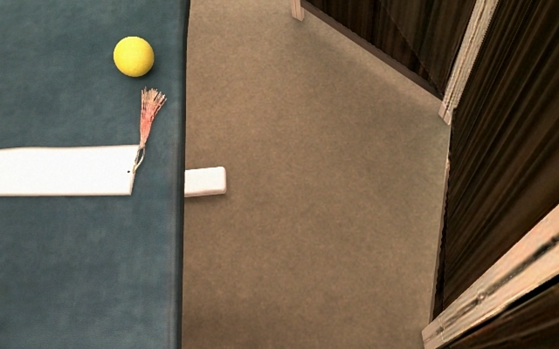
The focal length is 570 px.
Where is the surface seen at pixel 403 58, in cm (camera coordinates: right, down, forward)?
(32.2, -30.0, 146.8)

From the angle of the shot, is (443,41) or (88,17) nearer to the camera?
(88,17)

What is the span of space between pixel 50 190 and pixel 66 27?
0.259 meters

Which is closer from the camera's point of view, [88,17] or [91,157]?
[91,157]

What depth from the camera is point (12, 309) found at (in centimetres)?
67.4

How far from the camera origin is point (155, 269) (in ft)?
2.222

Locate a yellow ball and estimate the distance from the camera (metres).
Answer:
(141, 55), 0.747 metres

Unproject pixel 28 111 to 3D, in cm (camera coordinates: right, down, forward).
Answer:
(-34.6, -8.7, 78.1)

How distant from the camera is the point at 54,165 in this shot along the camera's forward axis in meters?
0.742

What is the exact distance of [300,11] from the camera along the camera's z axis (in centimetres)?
165.4

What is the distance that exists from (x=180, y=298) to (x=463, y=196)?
63.7 cm

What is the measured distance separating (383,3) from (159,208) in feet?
2.895

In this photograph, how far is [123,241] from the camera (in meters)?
0.695

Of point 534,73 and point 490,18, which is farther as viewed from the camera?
point 490,18

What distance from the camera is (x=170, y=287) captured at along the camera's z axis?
667 mm

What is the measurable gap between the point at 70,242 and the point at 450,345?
74.0 cm

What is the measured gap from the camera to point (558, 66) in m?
0.614

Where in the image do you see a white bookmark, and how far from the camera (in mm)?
(36, 167), 743 mm

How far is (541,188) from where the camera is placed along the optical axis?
60.5 centimetres
